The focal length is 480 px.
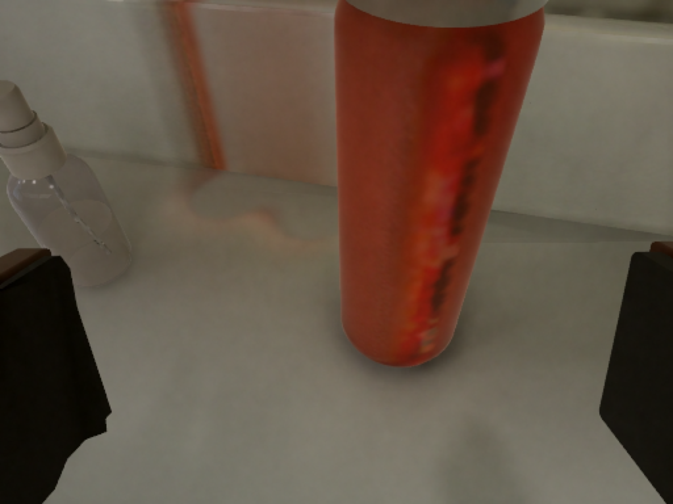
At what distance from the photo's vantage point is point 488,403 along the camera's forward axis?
194 millimetres

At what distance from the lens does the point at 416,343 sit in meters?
0.186

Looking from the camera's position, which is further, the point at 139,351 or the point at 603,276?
the point at 603,276

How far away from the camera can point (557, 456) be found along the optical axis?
18.0 centimetres

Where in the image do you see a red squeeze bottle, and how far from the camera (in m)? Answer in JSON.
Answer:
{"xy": [421, 152], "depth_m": 0.119}

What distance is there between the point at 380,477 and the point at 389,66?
142mm

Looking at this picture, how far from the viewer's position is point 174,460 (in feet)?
0.596

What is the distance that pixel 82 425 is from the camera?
0.215 feet

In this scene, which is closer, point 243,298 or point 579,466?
point 579,466

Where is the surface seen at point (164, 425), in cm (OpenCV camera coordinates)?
(-6.8, 6.9, 19.1)

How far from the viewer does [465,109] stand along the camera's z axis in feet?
0.362

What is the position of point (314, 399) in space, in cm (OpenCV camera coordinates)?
(-0.9, 6.0, 19.7)

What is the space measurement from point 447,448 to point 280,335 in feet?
0.276

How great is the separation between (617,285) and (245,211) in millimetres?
194

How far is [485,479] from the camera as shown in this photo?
17.5cm

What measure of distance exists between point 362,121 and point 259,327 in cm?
12.7

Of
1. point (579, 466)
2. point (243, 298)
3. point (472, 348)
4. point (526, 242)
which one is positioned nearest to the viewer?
point (579, 466)

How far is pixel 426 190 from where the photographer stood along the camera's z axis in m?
0.128

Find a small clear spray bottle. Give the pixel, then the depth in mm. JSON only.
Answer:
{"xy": [75, 229], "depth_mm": 207}
